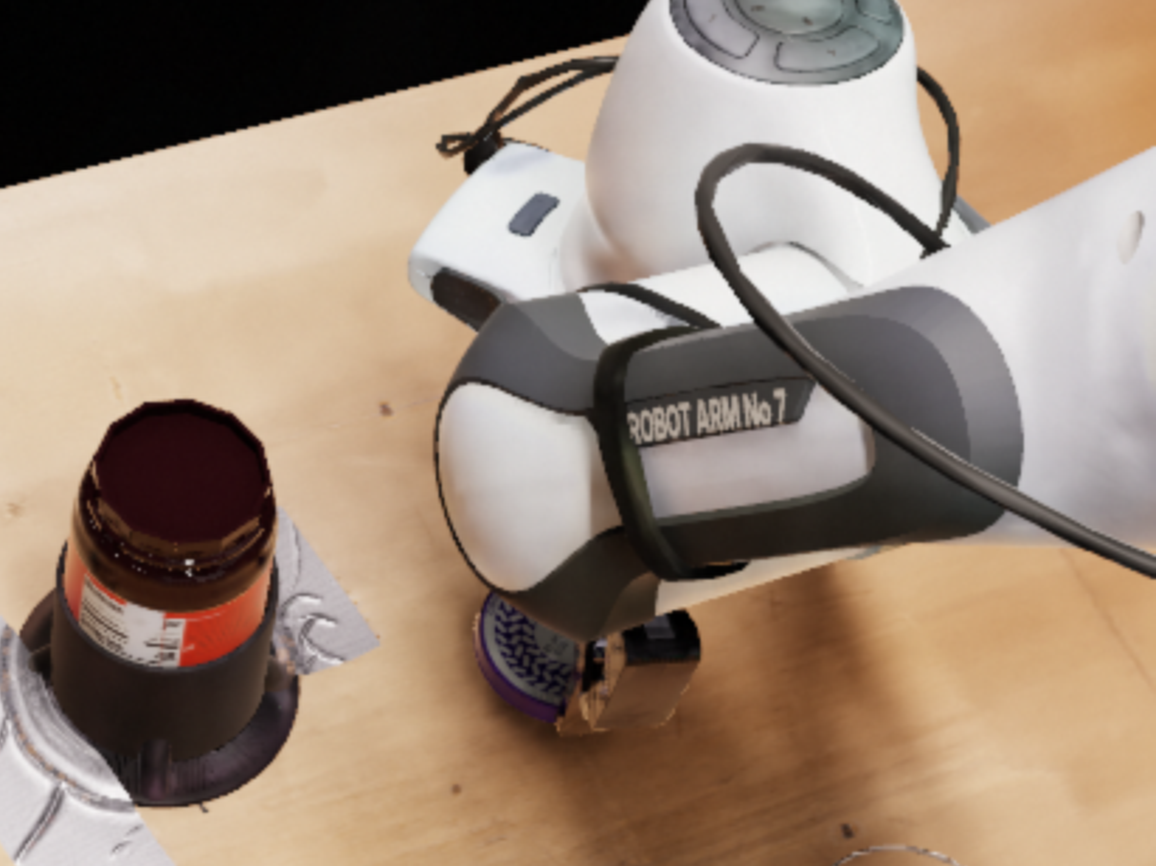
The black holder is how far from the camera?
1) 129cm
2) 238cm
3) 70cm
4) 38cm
1
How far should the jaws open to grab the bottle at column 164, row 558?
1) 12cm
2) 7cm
2
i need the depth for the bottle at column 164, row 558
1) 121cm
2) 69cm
1
